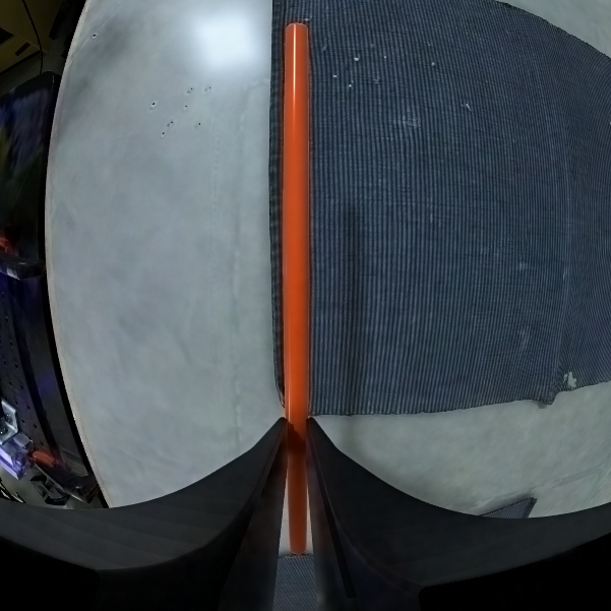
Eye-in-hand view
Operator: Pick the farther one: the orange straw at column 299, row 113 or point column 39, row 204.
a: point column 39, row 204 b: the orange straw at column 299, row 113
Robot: a
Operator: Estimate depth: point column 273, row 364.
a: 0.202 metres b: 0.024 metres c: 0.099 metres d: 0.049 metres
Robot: a
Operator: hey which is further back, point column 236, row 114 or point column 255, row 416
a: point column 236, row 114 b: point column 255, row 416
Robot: b
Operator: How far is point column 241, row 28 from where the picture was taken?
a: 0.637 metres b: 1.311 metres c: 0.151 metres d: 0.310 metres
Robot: c
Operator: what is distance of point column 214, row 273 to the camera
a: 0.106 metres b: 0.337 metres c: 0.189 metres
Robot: c
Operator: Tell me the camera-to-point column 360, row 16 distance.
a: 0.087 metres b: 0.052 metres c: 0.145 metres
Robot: c
